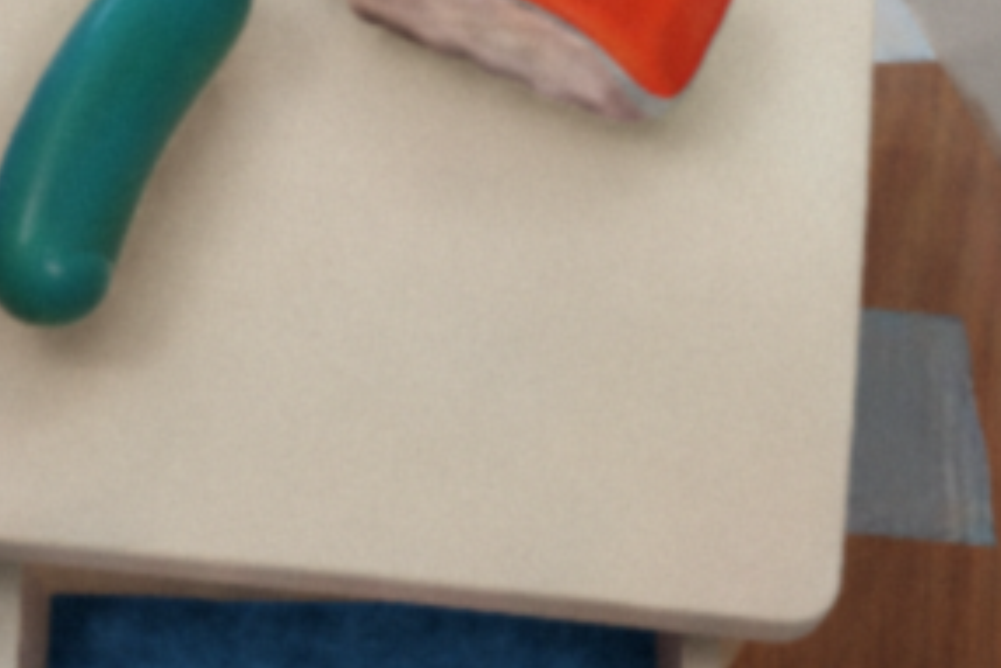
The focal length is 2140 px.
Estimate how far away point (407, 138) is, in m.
0.338
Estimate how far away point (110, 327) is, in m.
0.329
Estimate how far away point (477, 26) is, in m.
0.326
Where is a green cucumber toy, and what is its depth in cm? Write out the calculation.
Location: (124, 127)
Opposite edges: (38, 77), (171, 145)
Apparent size = √((171 - 38)² + (145 - 77)²) = 149 px
True size ≈ 2.2 cm
Distance from the camera = focal length · true size / apparent size = 2140 · 2.2 / 149 = 31.6 cm
